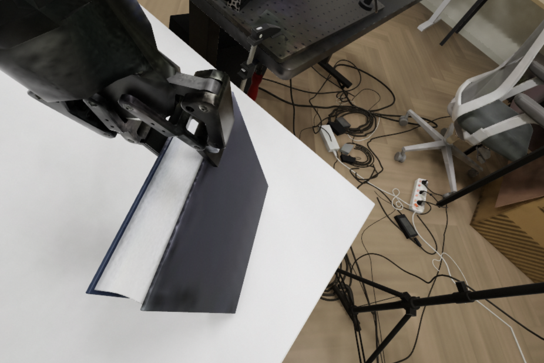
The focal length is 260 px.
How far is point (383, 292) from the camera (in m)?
1.26
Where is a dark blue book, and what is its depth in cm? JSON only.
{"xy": [165, 226], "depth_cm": 21.3}
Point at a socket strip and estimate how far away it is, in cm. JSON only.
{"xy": [413, 207], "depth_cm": 155.4}
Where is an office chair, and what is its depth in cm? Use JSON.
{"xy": [482, 105], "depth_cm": 132.9}
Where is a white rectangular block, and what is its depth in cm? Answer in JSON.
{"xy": [326, 139], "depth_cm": 159.8}
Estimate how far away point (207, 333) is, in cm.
37.5
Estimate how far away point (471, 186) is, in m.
1.47
